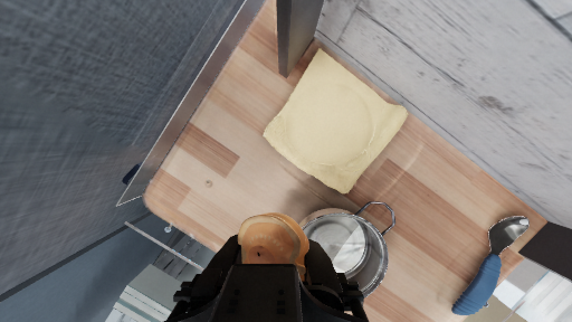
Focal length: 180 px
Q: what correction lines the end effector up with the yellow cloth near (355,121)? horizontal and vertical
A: 7.9 cm to the right; 9.9 cm up
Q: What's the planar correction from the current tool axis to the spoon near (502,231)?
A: 24.9 cm to the right; 2.1 cm down
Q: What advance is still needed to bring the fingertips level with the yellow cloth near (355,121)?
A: approximately 5.9 cm
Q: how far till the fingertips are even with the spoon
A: approximately 5.9 cm
